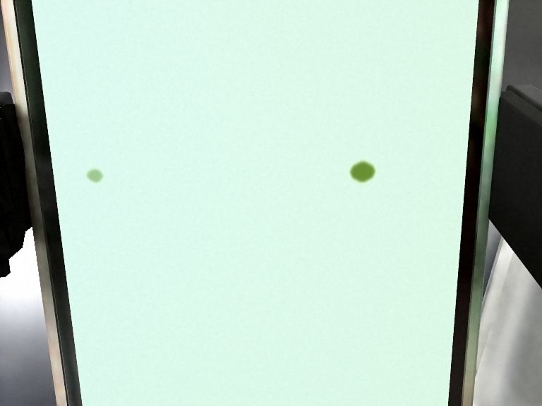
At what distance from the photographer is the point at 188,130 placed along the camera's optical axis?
0.262 feet

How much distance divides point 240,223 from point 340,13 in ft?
0.118

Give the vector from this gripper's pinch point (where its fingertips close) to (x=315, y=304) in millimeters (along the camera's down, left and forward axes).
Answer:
(27, -9, 1)

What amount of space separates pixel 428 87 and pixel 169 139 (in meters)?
0.041

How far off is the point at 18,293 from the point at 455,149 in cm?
16.7

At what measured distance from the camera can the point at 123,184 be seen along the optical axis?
0.269 ft

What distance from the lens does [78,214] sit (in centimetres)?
8.3

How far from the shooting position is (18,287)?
18.7 centimetres

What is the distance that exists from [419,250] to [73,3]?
66mm

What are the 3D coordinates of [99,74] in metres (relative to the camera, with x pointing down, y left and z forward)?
(-0.020, 0.026, 0.078)

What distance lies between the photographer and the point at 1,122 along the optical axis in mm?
73

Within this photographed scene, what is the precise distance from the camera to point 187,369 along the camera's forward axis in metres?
0.090

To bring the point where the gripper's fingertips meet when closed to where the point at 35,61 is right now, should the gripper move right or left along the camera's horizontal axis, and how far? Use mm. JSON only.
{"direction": "left", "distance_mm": 34}

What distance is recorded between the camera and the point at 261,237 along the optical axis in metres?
0.084

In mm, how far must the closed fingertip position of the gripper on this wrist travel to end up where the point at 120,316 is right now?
38

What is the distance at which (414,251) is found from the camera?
8.5 cm

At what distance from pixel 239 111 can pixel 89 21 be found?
2.6cm

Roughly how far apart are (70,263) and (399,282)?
0.055 meters

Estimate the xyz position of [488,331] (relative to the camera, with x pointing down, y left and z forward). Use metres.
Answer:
(0.047, -0.079, 0.187)

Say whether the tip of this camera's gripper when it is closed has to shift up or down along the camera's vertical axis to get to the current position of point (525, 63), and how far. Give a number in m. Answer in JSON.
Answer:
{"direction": "up", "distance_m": 0.037}

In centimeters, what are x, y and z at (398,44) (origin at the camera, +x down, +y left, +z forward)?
(-2.4, -1.9, 7.7)

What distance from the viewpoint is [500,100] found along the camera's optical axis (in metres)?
0.079
